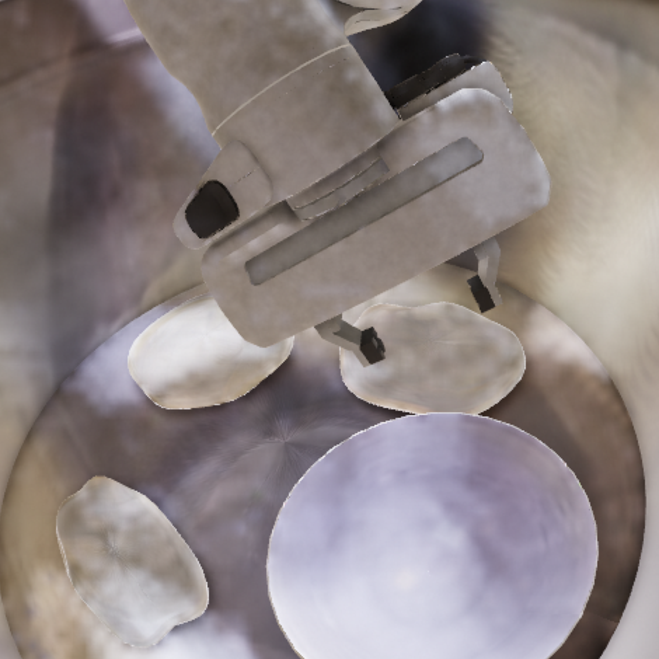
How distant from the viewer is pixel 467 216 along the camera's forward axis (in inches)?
7.94

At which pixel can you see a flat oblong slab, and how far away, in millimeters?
(103, 539), 212 millimeters

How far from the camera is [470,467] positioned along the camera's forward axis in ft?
0.699

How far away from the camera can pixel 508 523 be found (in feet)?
0.637

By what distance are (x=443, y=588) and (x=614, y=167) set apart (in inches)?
9.85

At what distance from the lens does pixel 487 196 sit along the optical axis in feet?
0.640

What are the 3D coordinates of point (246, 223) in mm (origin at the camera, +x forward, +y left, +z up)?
(208, 43, 54)

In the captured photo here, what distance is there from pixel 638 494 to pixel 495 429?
0.370ft

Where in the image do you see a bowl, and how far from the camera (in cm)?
(433,567), 19.5 cm

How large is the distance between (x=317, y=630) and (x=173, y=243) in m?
0.366

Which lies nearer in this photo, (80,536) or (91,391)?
(80,536)

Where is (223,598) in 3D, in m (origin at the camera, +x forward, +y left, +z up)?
(0.199, 0.053, -0.152)

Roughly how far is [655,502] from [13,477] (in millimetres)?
442

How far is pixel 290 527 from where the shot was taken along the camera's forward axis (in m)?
0.184

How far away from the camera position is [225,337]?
0.347 meters

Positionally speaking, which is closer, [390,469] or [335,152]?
[335,152]

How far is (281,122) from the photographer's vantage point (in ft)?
0.531

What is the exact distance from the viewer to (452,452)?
21.5 cm

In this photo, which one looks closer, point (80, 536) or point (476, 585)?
point (476, 585)
